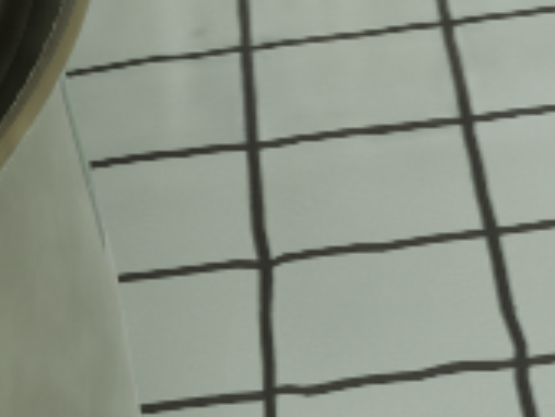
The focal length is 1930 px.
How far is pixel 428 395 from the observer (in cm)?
35.8

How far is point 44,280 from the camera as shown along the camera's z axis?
0.824 ft

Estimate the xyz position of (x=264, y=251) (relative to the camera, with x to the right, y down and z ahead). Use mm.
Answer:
(-3, 9, 398)

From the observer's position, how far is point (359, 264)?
1.280 ft

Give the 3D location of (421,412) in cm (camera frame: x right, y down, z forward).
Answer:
(2.7, 3.7, 35.5)

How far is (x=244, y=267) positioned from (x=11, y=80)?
16.4cm

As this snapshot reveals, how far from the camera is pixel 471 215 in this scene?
398mm

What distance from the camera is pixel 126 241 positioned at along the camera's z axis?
1.331 ft

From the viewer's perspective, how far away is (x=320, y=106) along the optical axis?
1.424 feet

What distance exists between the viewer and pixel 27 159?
0.246 metres

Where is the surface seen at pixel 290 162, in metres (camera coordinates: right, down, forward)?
(0.003, -0.010, 0.420)

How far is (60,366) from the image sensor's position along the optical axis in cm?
25.7

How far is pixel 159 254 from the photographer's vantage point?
1.315 ft
